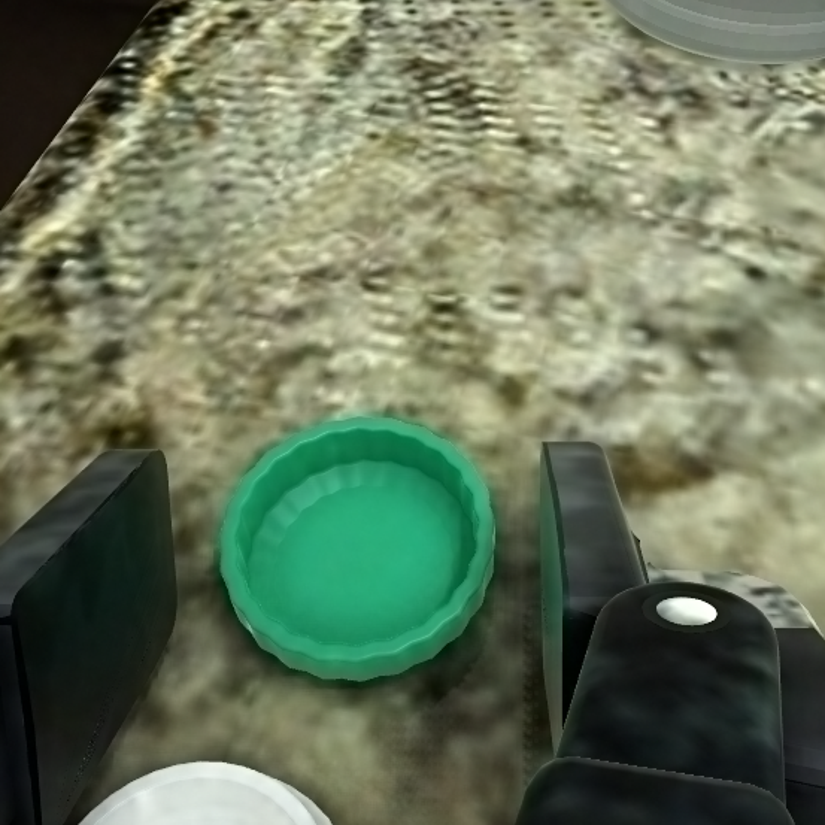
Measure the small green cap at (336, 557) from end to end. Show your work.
Real size: about 3.1 cm
Edge pixels: (229, 599), (489, 498)
Size in the image = sqrt((489 - 229)^2 + (599 - 498)^2) = 279 px
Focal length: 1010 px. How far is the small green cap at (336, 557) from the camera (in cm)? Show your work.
Depth = focal length * real size / size in the image = 1010 * 3.1 / 279 = 11.2 cm
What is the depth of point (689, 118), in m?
0.180
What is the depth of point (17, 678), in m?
0.076
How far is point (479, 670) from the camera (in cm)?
11.6
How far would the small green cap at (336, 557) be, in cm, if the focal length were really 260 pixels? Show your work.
Depth = focal length * real size / size in the image = 260 * 3.1 / 279 = 2.9 cm
